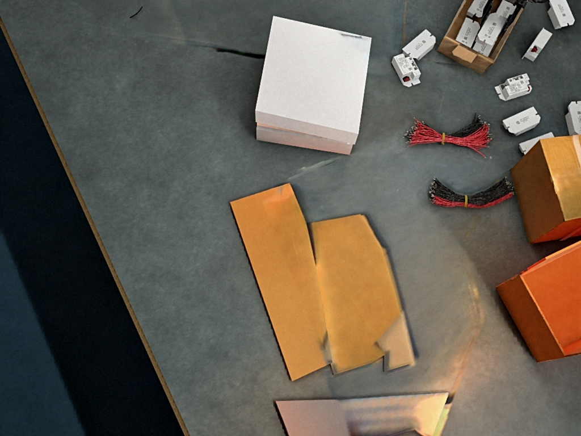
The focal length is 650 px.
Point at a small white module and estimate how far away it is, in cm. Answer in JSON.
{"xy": [426, 42], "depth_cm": 152.3}
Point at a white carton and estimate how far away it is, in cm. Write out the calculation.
Location: (307, 87)
Endpoints: (303, 132), (326, 27)
Size in the image = sqrt((326 - 303)**2 + (132 - 27)**2) = 107 px
Actual size ~ 23.1 cm
Depth = focal length * actual size / size in the image = 650 * 23.1 / 107 = 140.3 cm
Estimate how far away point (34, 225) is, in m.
2.174
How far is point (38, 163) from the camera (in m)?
2.238
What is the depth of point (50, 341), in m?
2.067
